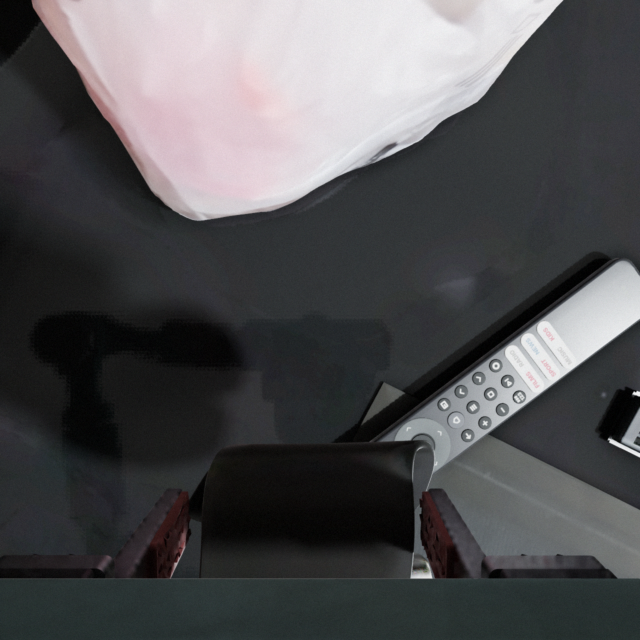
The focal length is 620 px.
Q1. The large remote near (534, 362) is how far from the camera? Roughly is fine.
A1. Roughly 35 cm

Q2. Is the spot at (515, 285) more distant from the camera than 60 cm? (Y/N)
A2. N

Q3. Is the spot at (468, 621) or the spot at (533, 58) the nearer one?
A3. The spot at (468, 621)

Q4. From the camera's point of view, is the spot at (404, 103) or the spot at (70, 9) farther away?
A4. The spot at (404, 103)

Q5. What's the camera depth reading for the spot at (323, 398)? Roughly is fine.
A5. Roughly 36 cm

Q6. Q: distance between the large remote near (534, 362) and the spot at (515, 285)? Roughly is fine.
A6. Roughly 5 cm

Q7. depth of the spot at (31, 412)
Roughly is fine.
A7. Roughly 36 cm

